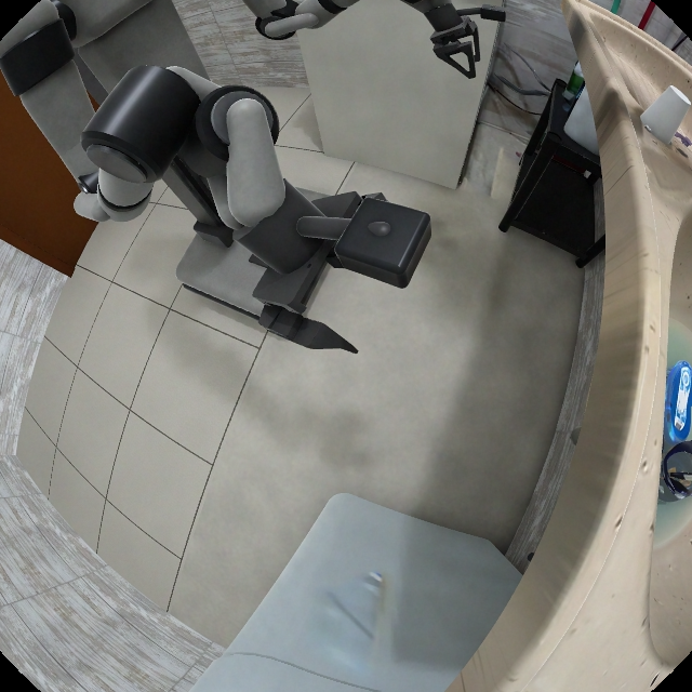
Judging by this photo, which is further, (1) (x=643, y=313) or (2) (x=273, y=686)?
(2) (x=273, y=686)

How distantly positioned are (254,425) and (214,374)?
0.795ft

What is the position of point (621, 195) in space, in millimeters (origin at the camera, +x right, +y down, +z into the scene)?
(182, -100, 137)

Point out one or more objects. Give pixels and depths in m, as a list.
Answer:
- black shelf [566,224]: 0.991 m
- navy sandal [687,444]: 0.214 m
- blue scrubbing brush [682,384]: 0.234 m

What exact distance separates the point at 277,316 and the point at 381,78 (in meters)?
0.994

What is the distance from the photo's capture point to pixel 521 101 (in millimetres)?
1003

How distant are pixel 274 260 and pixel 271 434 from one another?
910 mm

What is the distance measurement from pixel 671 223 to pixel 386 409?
93.5 cm

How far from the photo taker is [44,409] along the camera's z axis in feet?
3.786

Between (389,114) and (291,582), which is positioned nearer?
(291,582)

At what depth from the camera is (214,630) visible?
86.1 cm

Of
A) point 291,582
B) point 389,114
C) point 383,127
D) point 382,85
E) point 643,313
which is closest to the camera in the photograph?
point 643,313

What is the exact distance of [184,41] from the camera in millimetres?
322

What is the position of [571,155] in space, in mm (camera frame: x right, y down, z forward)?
(634, -537, 621)

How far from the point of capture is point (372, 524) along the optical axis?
2.389ft

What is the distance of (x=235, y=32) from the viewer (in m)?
1.059

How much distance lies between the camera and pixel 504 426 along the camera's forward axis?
953 millimetres

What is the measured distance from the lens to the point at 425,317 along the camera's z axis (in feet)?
3.476
